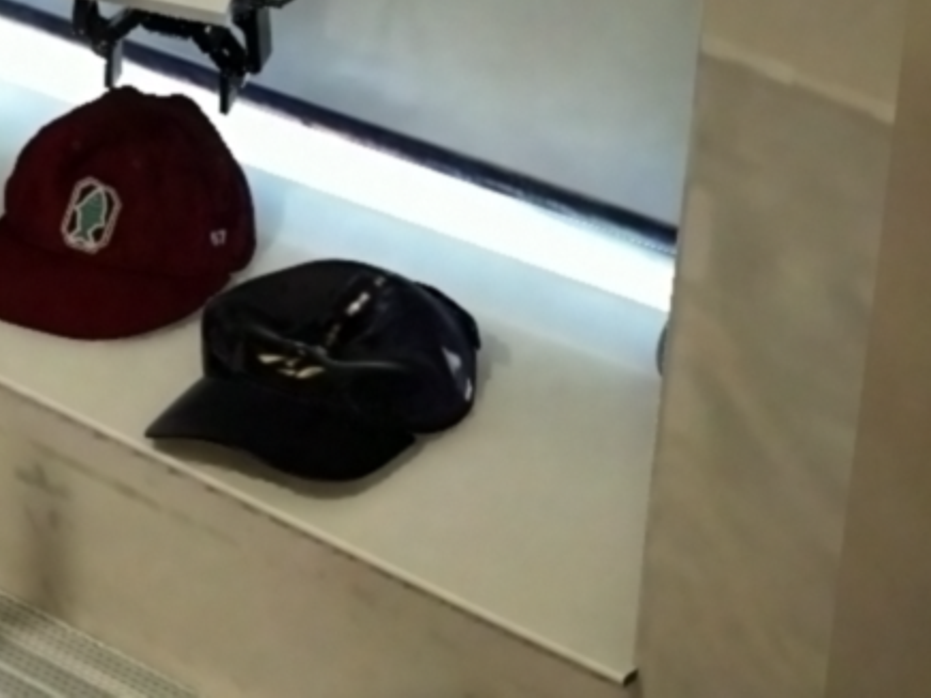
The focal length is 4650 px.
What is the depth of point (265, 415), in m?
3.11
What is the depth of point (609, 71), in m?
3.36
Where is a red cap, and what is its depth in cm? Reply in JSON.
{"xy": [97, 180], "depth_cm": 337.1}
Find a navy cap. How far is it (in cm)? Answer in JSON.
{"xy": [300, 351], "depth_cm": 318.9}
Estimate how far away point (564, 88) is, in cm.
338.7
